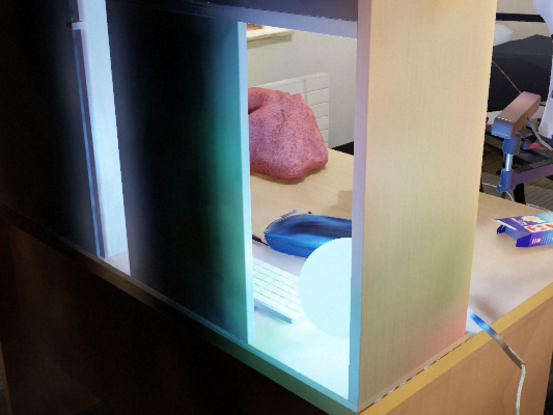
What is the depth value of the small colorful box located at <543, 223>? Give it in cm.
From the lens, the small colorful box located at <543, 223> is about 142 cm away.

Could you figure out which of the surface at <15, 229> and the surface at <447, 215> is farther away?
Depth comparison of the surface at <15, 229> and the surface at <447, 215>: the farther is the surface at <15, 229>.

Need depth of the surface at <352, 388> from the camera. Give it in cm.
The camera's distance to the surface at <352, 388> comes out to 95 cm.

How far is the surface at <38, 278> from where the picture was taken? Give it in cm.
In this image, the depth of the surface at <38, 278> is roughly 179 cm.

